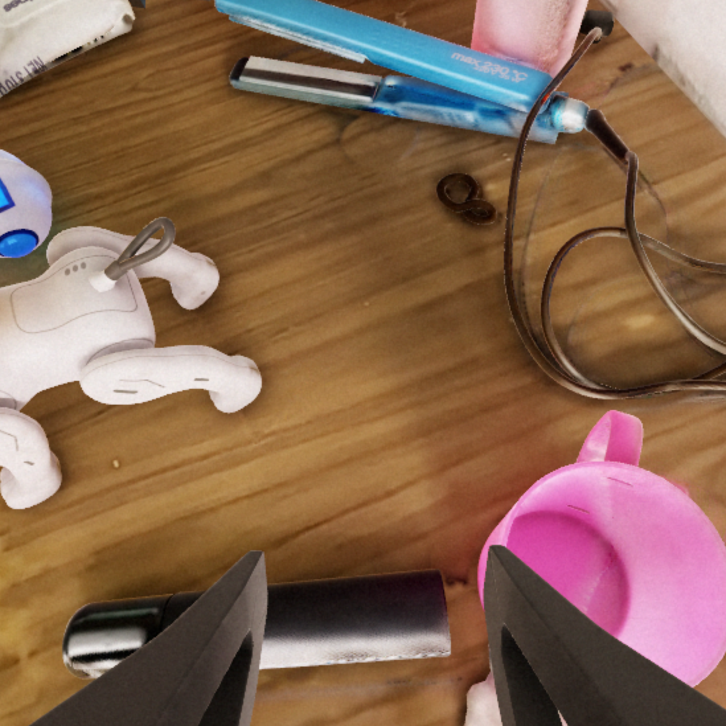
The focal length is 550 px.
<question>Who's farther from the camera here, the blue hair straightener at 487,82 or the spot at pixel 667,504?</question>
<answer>The blue hair straightener at 487,82</answer>
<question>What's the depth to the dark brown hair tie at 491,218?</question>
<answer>About 0.378 m</answer>
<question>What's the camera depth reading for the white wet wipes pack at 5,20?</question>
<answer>About 0.448 m</answer>
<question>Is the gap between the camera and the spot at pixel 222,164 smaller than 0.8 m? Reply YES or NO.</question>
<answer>YES</answer>
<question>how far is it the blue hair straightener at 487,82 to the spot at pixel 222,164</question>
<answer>About 0.197 m</answer>
